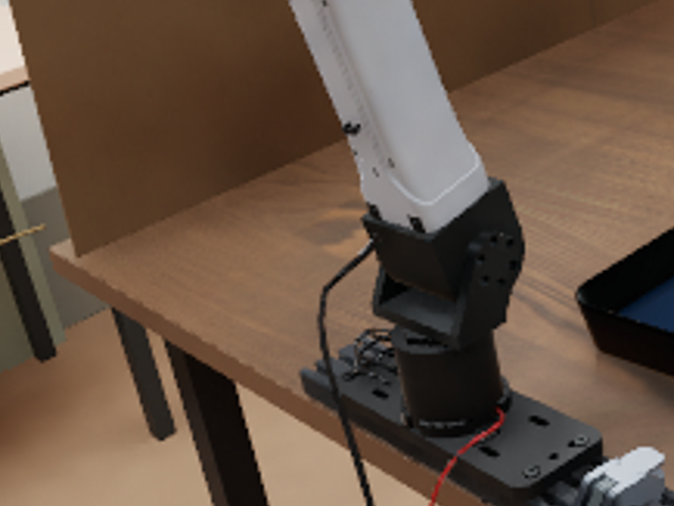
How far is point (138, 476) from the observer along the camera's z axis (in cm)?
239.5

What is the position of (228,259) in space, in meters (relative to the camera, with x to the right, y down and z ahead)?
(-0.095, 0.006, 1.228)

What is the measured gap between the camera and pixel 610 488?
756mm

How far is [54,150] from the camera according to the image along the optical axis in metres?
1.263

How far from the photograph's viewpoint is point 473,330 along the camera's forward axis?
2.648ft

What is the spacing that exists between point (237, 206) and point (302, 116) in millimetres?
131

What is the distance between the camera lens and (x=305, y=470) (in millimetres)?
2301

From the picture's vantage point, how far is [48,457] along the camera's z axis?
8.256ft

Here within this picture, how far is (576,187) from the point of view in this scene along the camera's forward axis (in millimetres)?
1212

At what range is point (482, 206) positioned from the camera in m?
0.803

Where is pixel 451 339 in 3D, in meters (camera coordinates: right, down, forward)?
(0.067, 0.051, 0.807)

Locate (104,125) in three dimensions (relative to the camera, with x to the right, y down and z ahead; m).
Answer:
(-0.211, -0.116, 1.285)

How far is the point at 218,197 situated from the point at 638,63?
0.472 m

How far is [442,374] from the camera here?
0.826 metres
